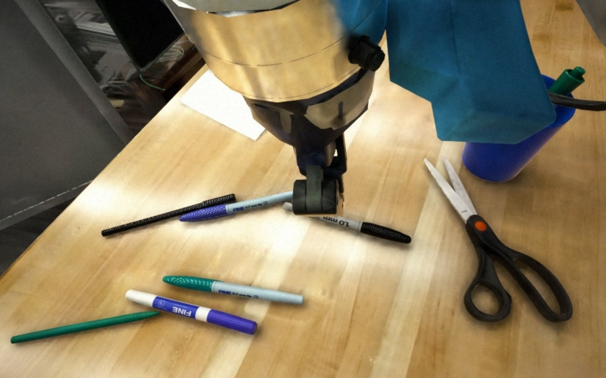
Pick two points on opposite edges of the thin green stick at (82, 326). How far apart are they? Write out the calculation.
Physical size ≈ 14.0 cm
Edges: (10, 340), (160, 312)
Apparent size = √((160 − 10)² + (340 − 312)²) = 153 px
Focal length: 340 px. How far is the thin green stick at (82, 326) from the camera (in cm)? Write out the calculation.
Distance = focal length × physical size ÷ apparent size = 340 × 14.0 ÷ 153 = 31.1 cm
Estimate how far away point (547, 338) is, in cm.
28.8
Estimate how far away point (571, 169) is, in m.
0.382
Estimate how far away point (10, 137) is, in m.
1.129
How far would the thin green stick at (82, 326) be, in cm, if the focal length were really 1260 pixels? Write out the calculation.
Distance = focal length × physical size ÷ apparent size = 1260 × 14.0 ÷ 153 = 115.3 cm
